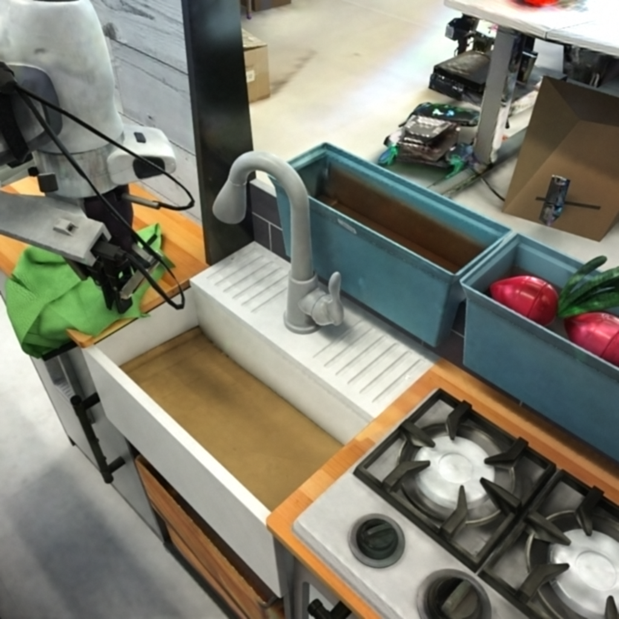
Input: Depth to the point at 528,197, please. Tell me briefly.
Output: 1908 mm, roughly.
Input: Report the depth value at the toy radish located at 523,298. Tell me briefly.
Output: Close to 563 mm.
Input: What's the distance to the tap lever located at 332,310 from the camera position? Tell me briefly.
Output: 692 mm or so.
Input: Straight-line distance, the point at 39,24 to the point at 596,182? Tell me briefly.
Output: It's about 1732 mm.
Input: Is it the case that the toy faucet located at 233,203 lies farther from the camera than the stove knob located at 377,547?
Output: Yes.
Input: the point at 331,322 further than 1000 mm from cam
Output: No.
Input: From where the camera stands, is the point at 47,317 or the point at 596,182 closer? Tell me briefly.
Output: It looks like the point at 47,317 is nearer.
